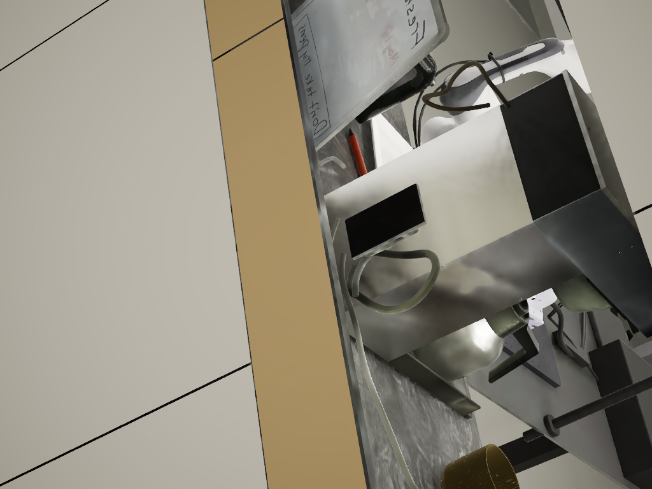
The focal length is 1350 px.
Q1. So how far away from us is the red pen located at <360, 163> in this picture?
(a) 1.6 feet
(b) 16.7 feet
(c) 7.6 feet
(d) 3.5 feet
A1. (c)

Q2. So how far away from us is point <572, 306> in this picture?
(a) 2.0 feet
(b) 3.7 feet
(c) 6.8 feet
(d) 1.1 feet
A2. (c)

Q3. So how far away from us is point <365, 413> in this picture?
(a) 8.9 feet
(b) 6.3 feet
(c) 12.6 feet
(d) 4.5 feet
A3. (b)

Q4. So how far away from us is point <230, 372> in this picture?
(a) 8.6 feet
(b) 4.1 feet
(c) 2.8 feet
(d) 5.9 feet
A4. (d)

